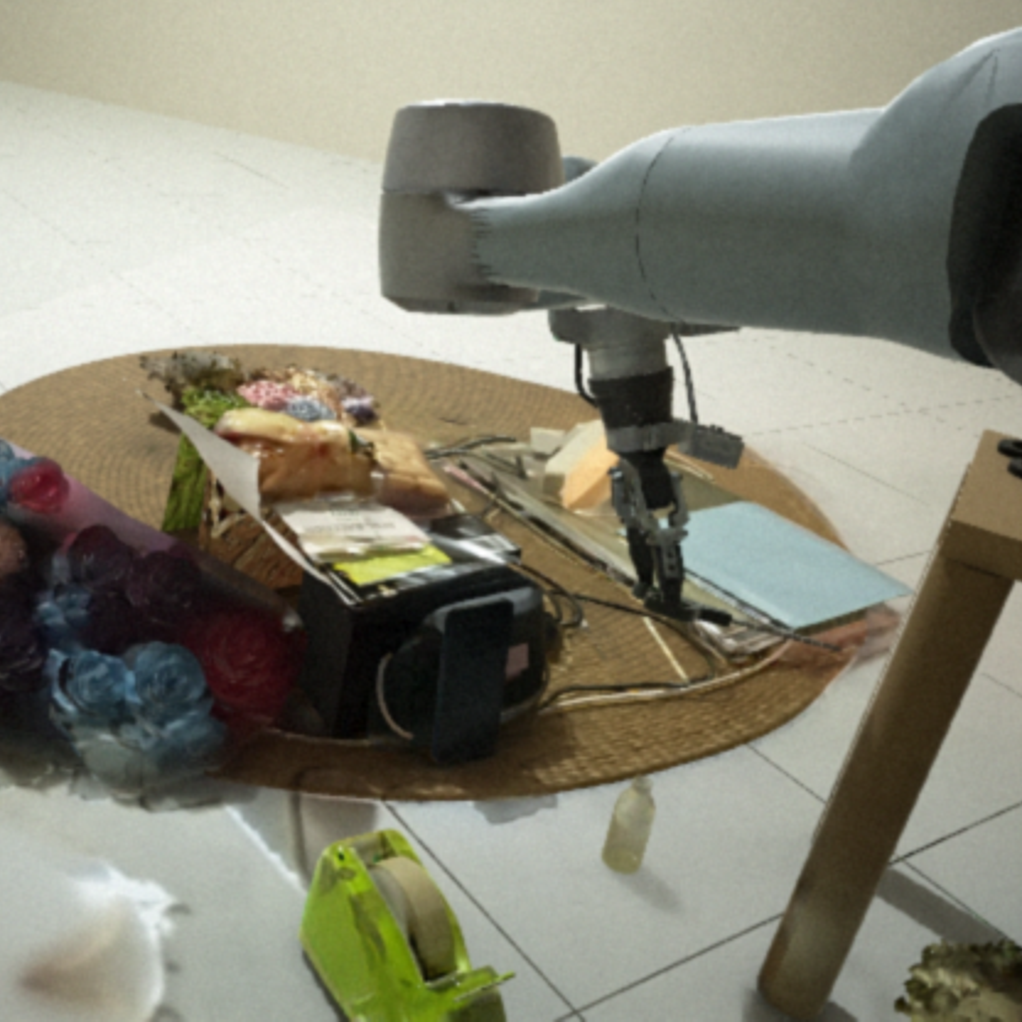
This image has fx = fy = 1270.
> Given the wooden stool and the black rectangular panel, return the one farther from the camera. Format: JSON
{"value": "black rectangular panel"}
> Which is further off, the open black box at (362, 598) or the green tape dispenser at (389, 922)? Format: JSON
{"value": "open black box"}
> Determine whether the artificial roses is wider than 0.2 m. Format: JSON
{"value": false}
